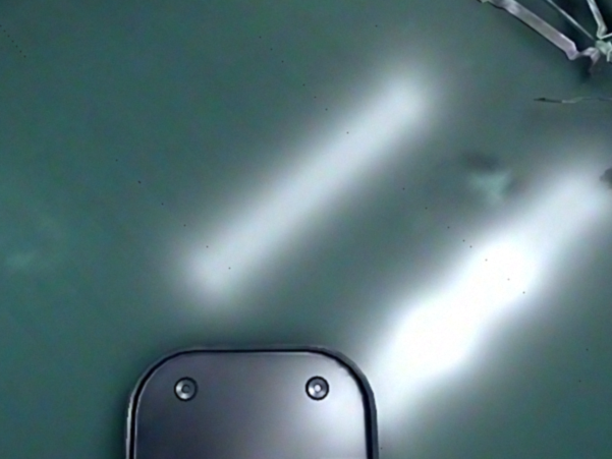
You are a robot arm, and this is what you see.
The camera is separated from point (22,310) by 10.0 cm.
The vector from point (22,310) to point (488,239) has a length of 9.6 cm.
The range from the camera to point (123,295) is 10.2 cm.
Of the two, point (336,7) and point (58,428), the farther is point (336,7).
